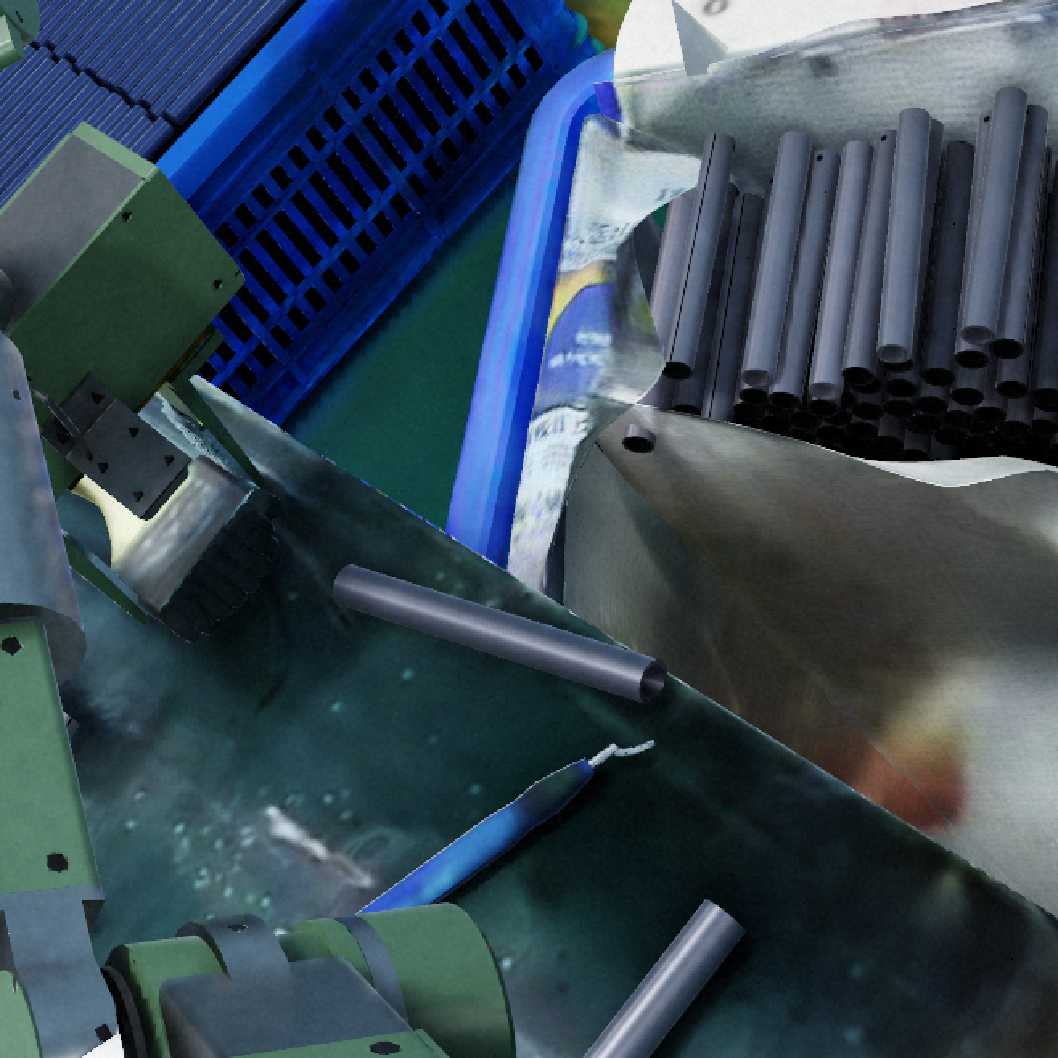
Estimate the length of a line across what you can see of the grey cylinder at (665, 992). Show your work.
Physical size ≈ 1.6 cm
Edges: (644, 976), (686, 1008)
Size in pixels = √((686 - 644)² + (1008 - 976)²) = 53 px
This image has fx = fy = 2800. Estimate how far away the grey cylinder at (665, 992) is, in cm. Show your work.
Distance = focal length × physical size / size in pixels = 2800 × 1.6 / 53 = 84.5 cm
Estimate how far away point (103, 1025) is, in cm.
62.6
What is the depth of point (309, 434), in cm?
224.8
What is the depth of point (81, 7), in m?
2.216
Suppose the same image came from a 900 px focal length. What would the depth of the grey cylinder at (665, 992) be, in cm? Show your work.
Distance = focal length × physical size / size in pixels = 900 × 1.6 / 53 = 27.2 cm
